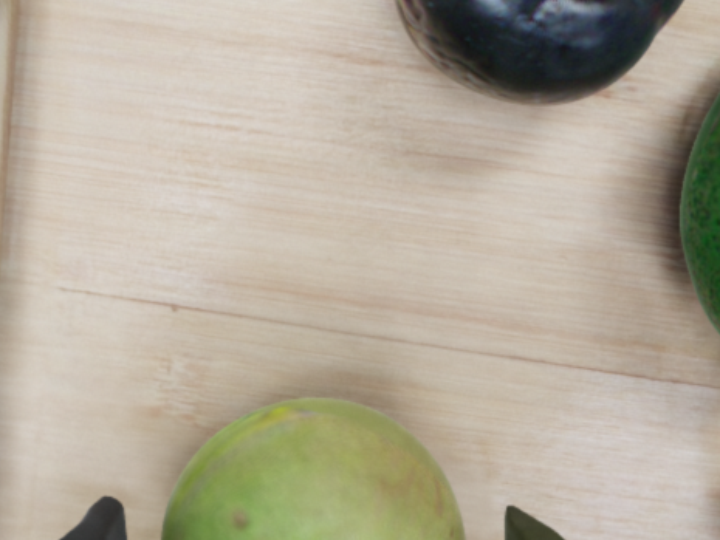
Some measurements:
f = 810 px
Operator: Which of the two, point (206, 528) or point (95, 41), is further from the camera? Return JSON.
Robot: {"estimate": "point (95, 41)"}
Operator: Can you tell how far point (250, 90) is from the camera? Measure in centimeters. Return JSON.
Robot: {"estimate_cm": 20}
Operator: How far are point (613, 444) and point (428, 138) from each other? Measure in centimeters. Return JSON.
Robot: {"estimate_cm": 10}
